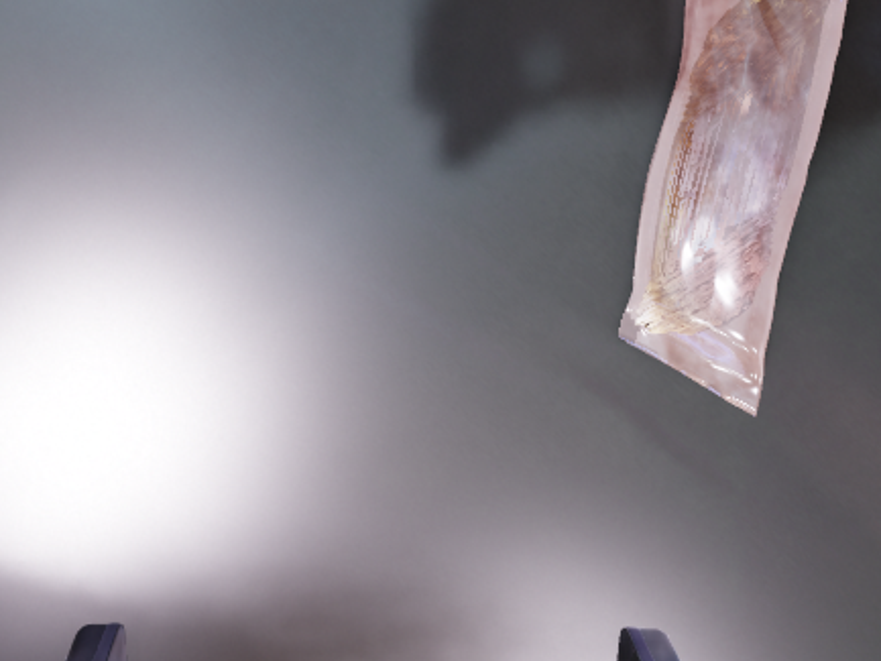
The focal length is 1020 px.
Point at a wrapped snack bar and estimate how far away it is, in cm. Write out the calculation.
Position in the image: (751, 98)
Edge pixels: (655, 149), (805, 175)
Size in the image = sqrt((805 - 655)**2 + (175 - 149)**2) = 152 px
Real size ~ 3.9 cm
Depth = focal length * real size / size in the image = 1020 * 3.9 / 152 = 26.2 cm
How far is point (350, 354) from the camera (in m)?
0.31
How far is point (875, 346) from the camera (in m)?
0.30
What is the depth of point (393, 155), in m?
0.29
